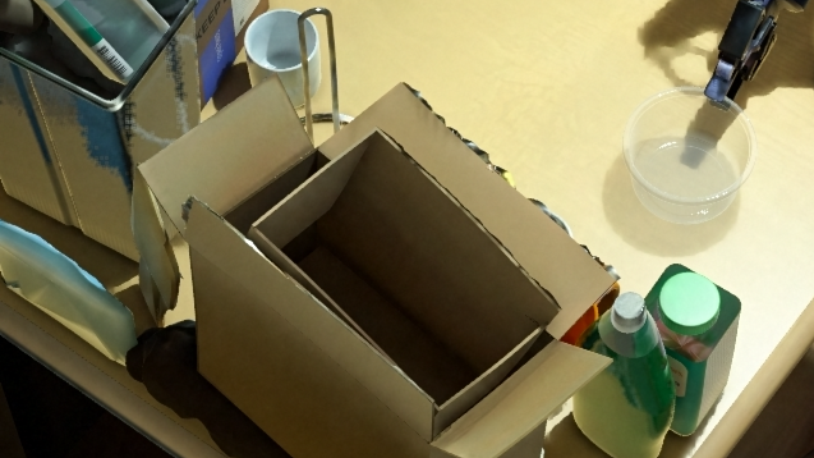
<question>Can the hand, opened 60 centimeters, get around the large open cardboard box at 300,282?</question>
<answer>yep</answer>
<question>Can the hand, opened 6 centimeters, get around the plastic bowl at 708,166?</question>
<answer>nope</answer>
<question>Depth reading at the plastic bowl at 708,166?</question>
<answer>approximately 290 centimeters</answer>
<question>Say the depth of the large open cardboard box at 300,282.</question>
<answer>approximately 238 centimeters</answer>
